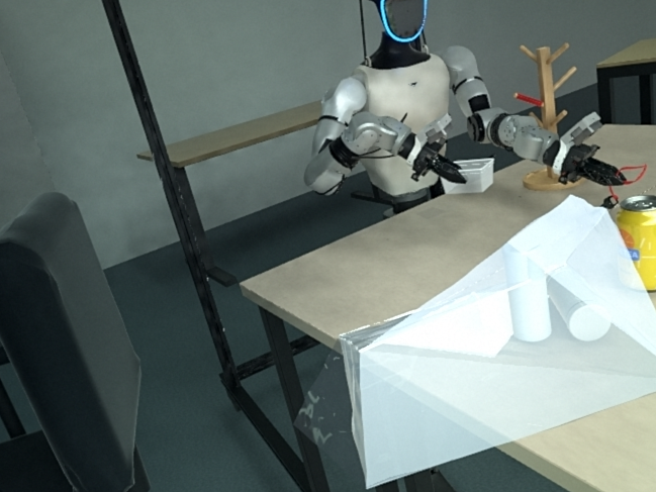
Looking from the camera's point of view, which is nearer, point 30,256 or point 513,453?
point 513,453

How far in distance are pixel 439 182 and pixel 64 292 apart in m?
1.591

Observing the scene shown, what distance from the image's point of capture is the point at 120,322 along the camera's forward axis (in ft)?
3.898

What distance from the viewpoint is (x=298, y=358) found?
2.394 metres

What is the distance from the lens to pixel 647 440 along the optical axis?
0.530m

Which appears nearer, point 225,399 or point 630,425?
point 630,425

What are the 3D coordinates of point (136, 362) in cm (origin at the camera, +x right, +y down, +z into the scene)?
(-38.5, 23.4, 122.0)

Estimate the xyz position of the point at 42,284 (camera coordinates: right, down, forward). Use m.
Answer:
(-0.380, 0.051, 0.812)

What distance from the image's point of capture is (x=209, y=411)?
218.0cm

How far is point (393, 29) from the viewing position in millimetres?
1218

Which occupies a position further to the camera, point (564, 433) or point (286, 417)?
point (286, 417)

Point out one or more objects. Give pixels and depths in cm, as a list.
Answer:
- clear plastic bag [366, 397]: 55.9 cm
- wooden tree stand [547, 106]: 119.4 cm
- translucent plastic box [480, 181]: 110.7 cm

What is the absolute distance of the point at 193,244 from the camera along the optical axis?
1.838m

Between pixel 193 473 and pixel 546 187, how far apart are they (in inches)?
53.98

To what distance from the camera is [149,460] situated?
1.994 m

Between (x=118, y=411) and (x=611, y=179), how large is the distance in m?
0.902

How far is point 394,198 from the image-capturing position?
1.440 metres

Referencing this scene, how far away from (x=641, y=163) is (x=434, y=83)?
0.468m
